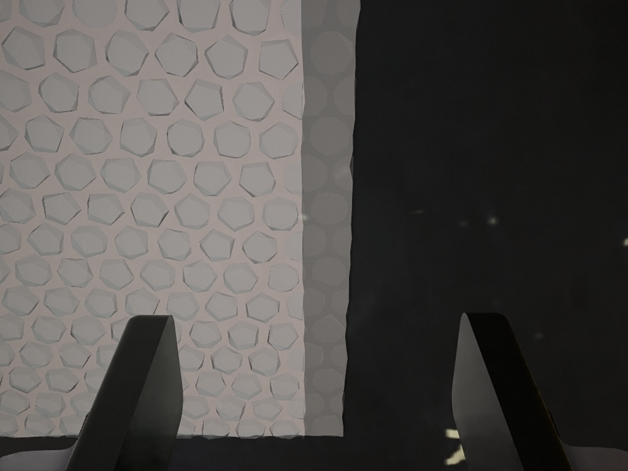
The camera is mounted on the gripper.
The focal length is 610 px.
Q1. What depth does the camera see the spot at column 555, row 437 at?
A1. 7.6 centimetres

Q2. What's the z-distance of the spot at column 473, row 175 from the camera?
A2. 16.2 centimetres

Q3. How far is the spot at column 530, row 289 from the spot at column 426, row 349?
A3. 3.7 centimetres

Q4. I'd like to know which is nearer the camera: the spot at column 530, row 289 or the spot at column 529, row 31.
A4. the spot at column 529, row 31

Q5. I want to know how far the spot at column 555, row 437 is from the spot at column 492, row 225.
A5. 9.9 centimetres

